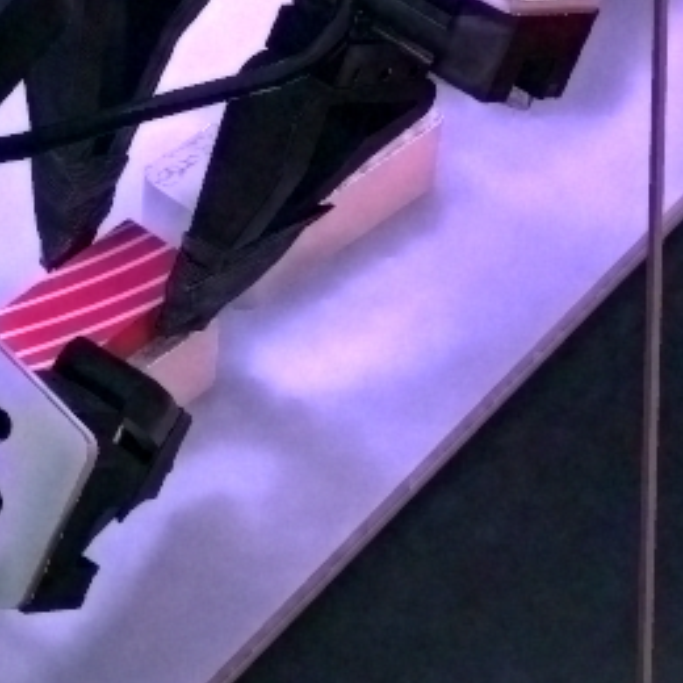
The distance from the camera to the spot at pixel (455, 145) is 151 centimetres.
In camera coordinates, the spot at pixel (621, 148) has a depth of 152 centimetres.
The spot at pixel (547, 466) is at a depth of 144 centimetres.
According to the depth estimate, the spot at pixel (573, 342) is 148 centimetres from the camera.
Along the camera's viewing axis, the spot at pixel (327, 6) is 136 centimetres out.
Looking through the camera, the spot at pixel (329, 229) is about 147 centimetres away.
